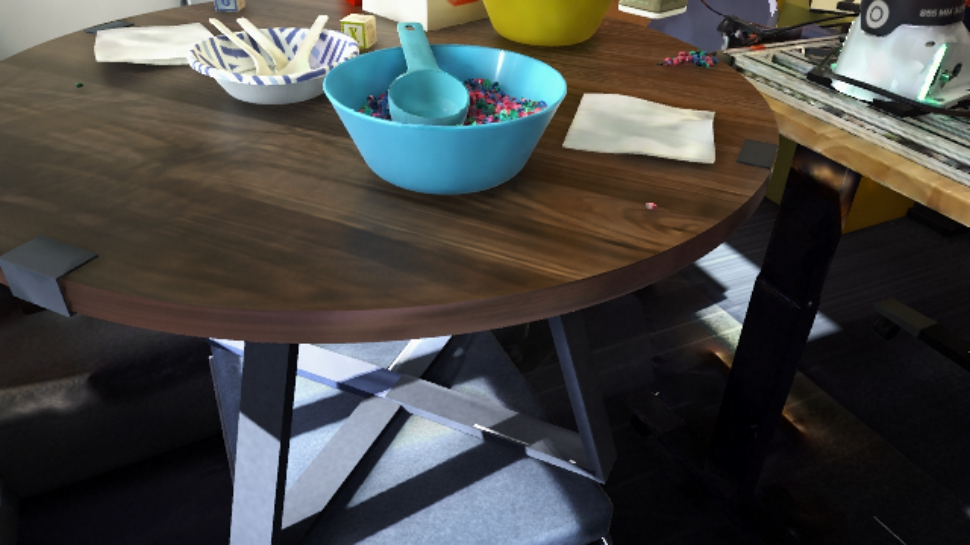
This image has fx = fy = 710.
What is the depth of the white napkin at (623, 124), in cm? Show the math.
True size ≈ 12.1 cm
Endpoints: (573, 119), (713, 133)
Size in pixels = sqrt((713 - 573)^2 + (133 - 119)^2) = 141 px
Depth = focal length * true size / size in pixels = 710 * 12.1 / 141 = 60.9 cm
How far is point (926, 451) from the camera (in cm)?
170.7
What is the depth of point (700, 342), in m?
2.03
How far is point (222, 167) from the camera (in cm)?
53.7
